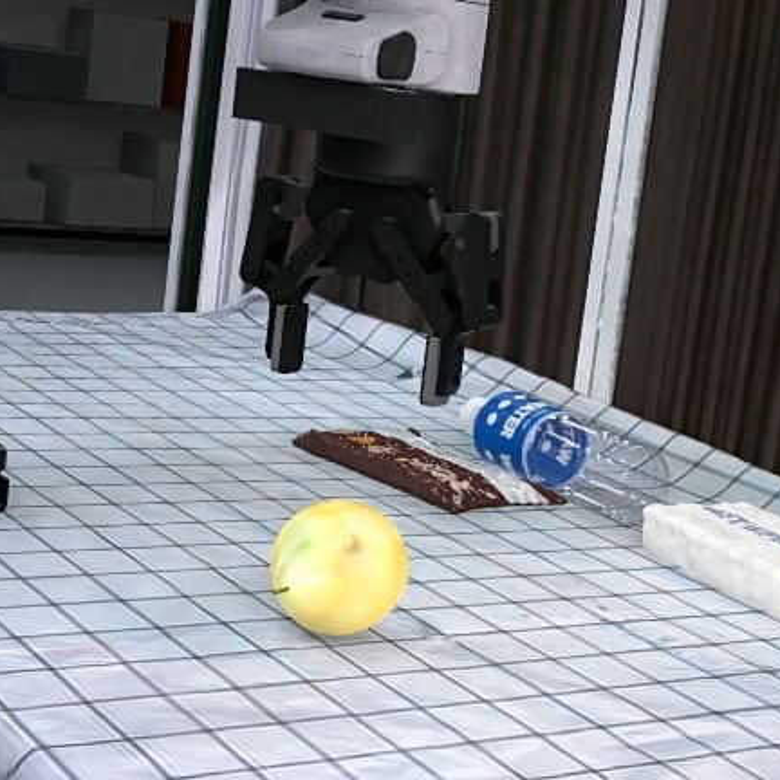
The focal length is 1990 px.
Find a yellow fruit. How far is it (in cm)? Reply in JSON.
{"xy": [365, 569], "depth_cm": 105.4}
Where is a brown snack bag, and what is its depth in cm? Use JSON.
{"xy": [408, 473], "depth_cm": 141.9}
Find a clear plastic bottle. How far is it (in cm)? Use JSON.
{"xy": [517, 428], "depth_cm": 149.4}
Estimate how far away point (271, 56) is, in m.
0.965
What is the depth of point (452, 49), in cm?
100.4
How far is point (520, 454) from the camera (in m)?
1.484
